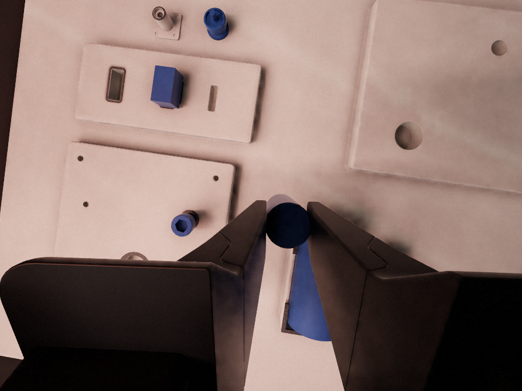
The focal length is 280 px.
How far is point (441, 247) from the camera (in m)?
0.19
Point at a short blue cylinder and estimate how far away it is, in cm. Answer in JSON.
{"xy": [293, 219], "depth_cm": 9.8}
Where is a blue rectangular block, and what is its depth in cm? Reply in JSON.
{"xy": [164, 81], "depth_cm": 16.7}
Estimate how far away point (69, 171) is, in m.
0.19
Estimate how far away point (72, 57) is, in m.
0.19
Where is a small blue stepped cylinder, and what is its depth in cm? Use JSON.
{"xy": [219, 27], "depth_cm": 17.4}
